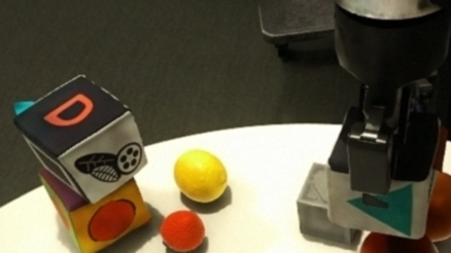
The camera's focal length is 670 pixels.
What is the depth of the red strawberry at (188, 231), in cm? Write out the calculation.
Physical size ≈ 4.4 cm
Edge pixels: (160, 231), (204, 231)
Apparent size = 204 - 160 = 44 px
Distance from the camera = focal length * physical size / apparent size = 670 * 4.4 / 44 = 67.0 cm
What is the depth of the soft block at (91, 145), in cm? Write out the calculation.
Physical size ≈ 10.9 cm
Edge pixels: (54, 90), (119, 187)
Apparent size = sqrt((119 - 54)^2 + (187 - 90)^2) = 117 px
Distance from the camera = focal length * physical size / apparent size = 670 * 10.9 / 117 = 62.4 cm
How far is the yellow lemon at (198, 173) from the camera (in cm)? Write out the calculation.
Physical size ≈ 6.0 cm
Edge pixels: (180, 155), (220, 195)
Apparent size = sqrt((220 - 180)^2 + (195 - 155)^2) = 57 px
Distance from the camera = focal length * physical size / apparent size = 670 * 6.0 / 57 = 70.5 cm
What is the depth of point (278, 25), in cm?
84.2
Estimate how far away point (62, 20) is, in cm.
225.4
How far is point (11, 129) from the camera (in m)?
1.928
